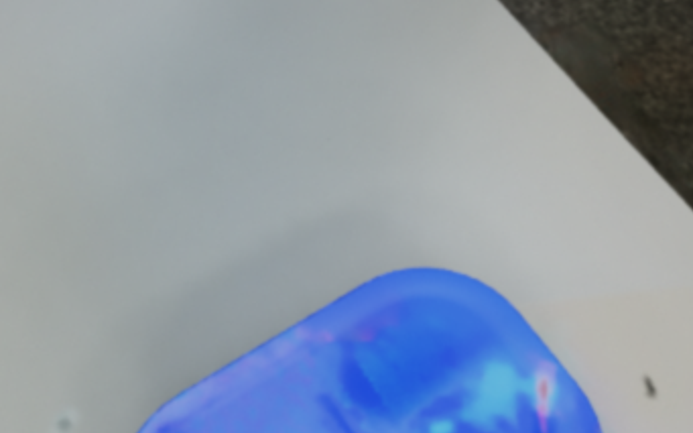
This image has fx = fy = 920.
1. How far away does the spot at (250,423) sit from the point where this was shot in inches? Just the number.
10.4
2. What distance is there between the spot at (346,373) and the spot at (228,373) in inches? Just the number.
1.4
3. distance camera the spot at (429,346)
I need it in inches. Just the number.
10.9
